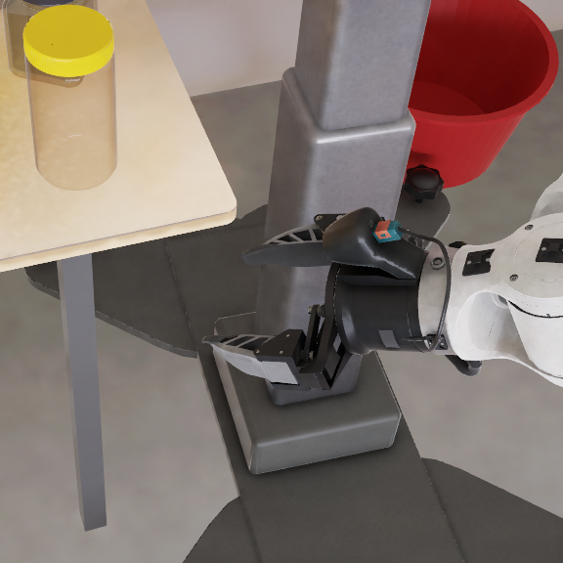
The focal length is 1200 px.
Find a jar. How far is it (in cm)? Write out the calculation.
Pixel: (86, 140)
Edge pixels: (31, 122), (116, 119)
Size in the image = √((116 - 31)² + (122 - 119)²) = 85 px
Physical size ≈ 7.2 cm
Distance from the camera = focal length · physical size / size in the image = 1200 · 7.2 / 85 = 101.6 cm
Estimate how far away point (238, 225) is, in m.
1.914
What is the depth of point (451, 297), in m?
0.781
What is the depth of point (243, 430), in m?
1.611
